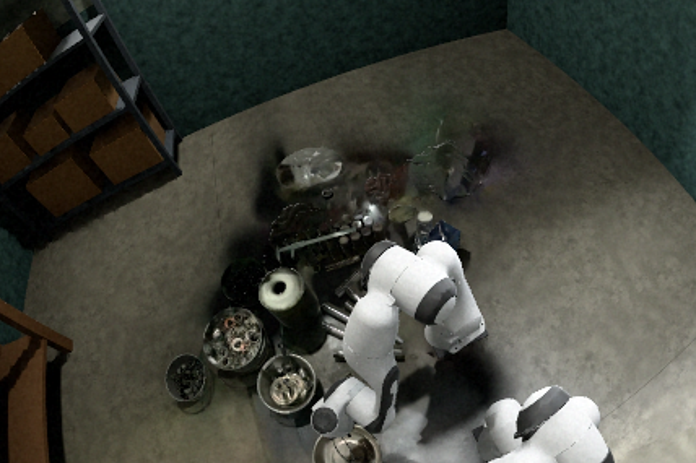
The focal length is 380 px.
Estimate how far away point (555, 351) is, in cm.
119.7
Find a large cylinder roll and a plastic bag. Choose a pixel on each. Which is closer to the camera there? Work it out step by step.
Large cylinder roll: at (287, 307), depth ~ 125.1 cm
Plastic bag: at (296, 177), depth ~ 179.4 cm
Depths: 125.1 < 179.4
Answer: large cylinder roll
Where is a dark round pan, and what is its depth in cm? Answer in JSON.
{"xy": [228, 270], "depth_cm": 154.7}
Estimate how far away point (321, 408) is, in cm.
83.8
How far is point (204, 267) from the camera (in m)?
1.666
